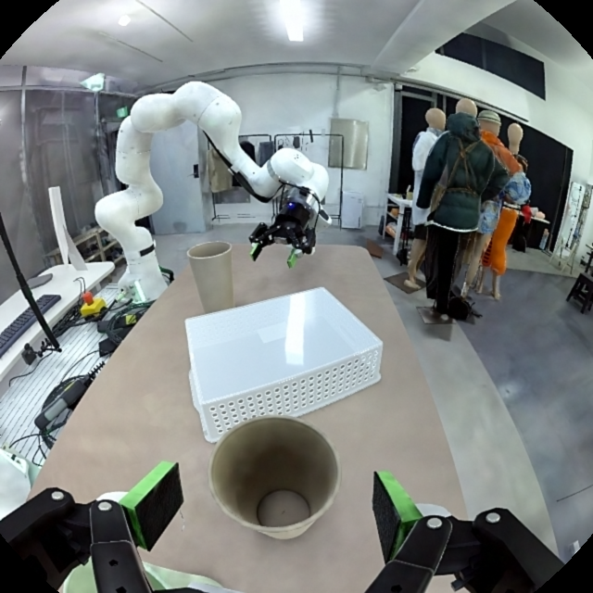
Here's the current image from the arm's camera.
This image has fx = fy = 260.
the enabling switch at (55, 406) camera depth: 389 mm
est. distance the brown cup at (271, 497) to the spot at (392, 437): 179 mm
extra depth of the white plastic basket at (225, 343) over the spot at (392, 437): 63 mm
